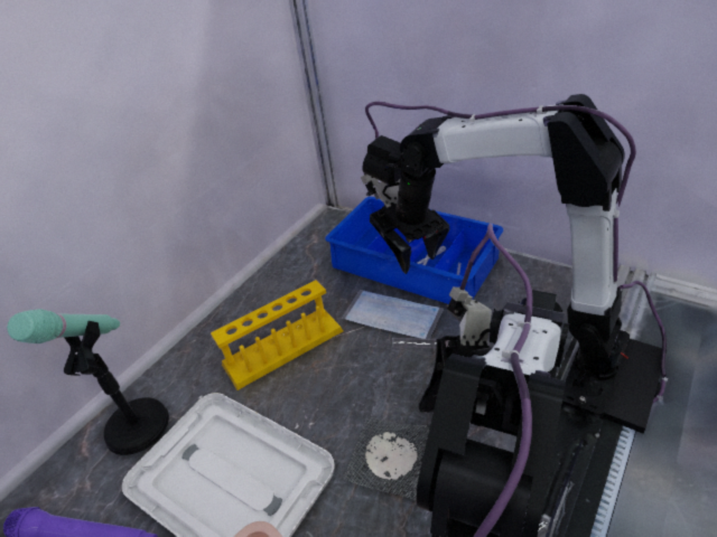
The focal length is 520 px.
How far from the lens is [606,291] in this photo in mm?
779

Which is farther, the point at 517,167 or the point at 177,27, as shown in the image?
the point at 517,167

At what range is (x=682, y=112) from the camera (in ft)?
2.92

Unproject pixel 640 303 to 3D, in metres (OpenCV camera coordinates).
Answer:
(0.560, 0.070, 1.039)

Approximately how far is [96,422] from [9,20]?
0.67m

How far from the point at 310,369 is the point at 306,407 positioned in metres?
0.09

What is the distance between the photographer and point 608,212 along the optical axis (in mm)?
707

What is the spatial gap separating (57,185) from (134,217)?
15.7cm

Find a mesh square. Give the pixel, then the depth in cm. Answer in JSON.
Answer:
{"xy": [406, 467], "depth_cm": 81.3}

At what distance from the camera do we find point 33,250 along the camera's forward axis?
83.5cm

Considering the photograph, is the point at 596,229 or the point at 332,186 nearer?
the point at 596,229

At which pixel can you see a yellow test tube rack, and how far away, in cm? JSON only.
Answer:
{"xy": [270, 356], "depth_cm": 101.1}

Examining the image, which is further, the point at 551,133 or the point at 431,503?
the point at 551,133

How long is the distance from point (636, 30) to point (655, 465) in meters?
0.69

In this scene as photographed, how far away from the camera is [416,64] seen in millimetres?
1103

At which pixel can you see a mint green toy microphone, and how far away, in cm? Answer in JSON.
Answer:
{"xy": [21, 326], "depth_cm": 66.4}

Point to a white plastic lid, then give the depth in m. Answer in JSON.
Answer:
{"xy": [231, 446], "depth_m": 0.879}

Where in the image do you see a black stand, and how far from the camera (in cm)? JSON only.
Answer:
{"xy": [149, 424], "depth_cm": 91.5}

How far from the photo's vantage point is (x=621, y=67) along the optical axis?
898 mm

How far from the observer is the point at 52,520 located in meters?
0.77

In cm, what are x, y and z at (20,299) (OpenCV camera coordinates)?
(-54.3, 4.9, 84.0)

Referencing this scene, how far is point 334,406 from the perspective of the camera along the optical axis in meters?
0.92

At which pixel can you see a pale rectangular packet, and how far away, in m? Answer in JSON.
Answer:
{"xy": [426, 322], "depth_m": 1.043}
